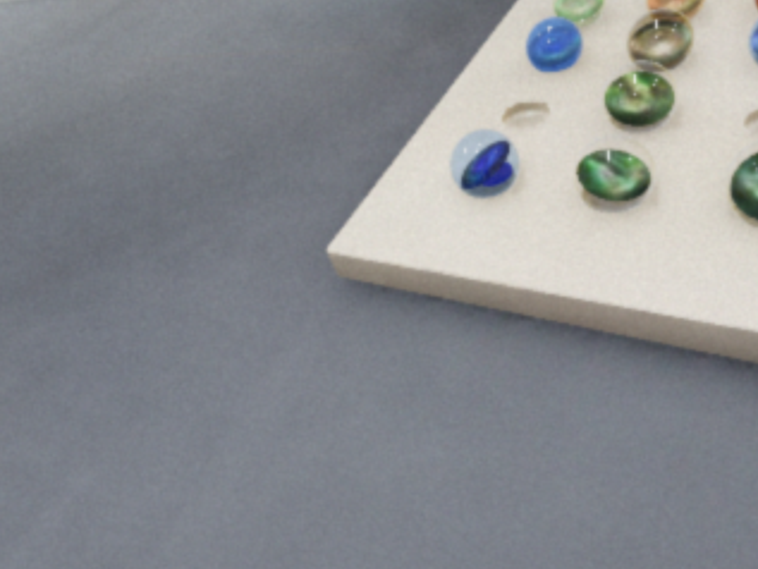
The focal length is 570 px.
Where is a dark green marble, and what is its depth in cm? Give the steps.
Position in the image: (615, 166)
Edge pixels: (574, 173), (655, 173)
Size in the image = 655 - 574 = 81 px
Actual size ≈ 1.3 cm
Distance from the camera = focal length · actual size / size in the image = 570 · 1.3 / 81 = 9.1 cm
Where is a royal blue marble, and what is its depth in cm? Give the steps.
Position in the image: (477, 154)
Edge pixels: (450, 163), (521, 163)
Size in the image = 521 - 450 = 71 px
Actual size ≈ 1.3 cm
Distance from the camera = focal length · actual size / size in the image = 570 · 1.3 / 71 = 10.4 cm
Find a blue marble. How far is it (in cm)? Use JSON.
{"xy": [553, 39], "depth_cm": 13.6}
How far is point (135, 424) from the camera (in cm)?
9.9
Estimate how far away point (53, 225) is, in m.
0.160
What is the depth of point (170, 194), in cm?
15.7
